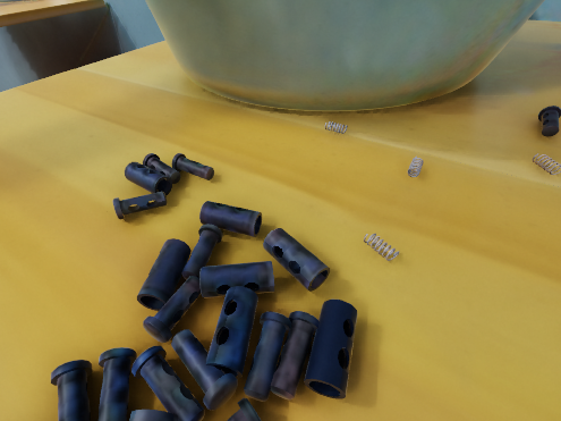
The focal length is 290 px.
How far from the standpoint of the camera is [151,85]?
0.190 m

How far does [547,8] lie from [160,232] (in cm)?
40.4

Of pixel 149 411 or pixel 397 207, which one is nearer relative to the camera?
pixel 149 411

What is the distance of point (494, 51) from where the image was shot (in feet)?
0.519

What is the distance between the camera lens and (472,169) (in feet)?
0.393

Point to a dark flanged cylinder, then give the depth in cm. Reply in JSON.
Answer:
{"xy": [119, 376], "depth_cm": 5.1}

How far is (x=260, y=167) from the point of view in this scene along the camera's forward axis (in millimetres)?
119

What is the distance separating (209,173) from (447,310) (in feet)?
0.279

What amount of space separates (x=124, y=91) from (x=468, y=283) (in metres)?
0.208

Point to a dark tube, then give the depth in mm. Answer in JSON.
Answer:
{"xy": [212, 216], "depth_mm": 86}

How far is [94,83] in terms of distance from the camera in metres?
0.194

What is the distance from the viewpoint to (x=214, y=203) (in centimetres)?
8.8

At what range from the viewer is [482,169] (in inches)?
4.72

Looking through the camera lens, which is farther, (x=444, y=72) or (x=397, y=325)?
(x=444, y=72)

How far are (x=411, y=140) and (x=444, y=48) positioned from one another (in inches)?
1.51

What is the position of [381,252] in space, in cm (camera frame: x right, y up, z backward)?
(2.9, -1.3, -8.6)

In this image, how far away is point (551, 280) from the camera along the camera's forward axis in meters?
0.081

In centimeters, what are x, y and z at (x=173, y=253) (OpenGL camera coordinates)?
(-2.9, -1.2, -7.3)

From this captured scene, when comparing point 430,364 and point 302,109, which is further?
point 302,109
